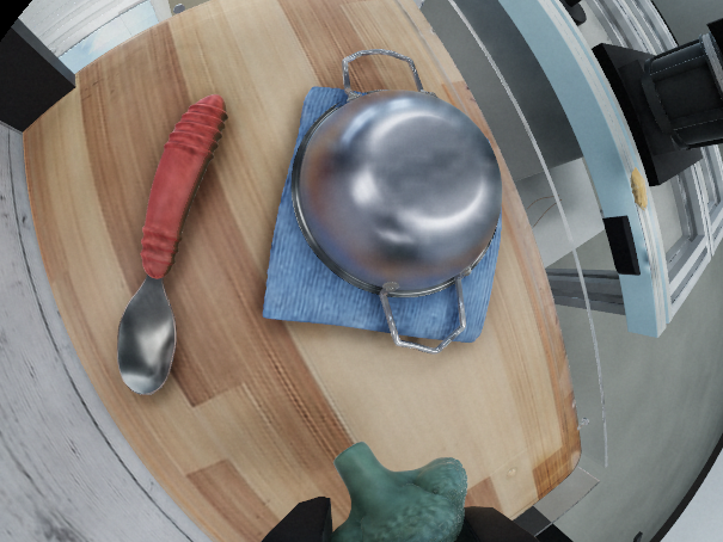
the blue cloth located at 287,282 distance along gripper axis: 16 millimetres.
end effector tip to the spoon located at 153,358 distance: 123 millimetres.
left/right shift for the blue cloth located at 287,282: 43 millimetres left.
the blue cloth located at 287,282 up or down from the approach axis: Up.
